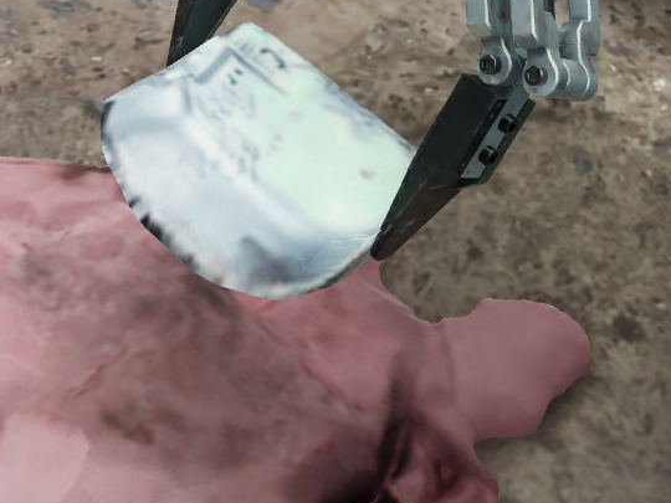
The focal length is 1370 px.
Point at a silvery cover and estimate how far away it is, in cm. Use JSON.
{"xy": [295, 144], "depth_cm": 39.1}
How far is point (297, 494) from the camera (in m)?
0.404
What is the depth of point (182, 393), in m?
0.432
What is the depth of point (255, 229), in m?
0.375
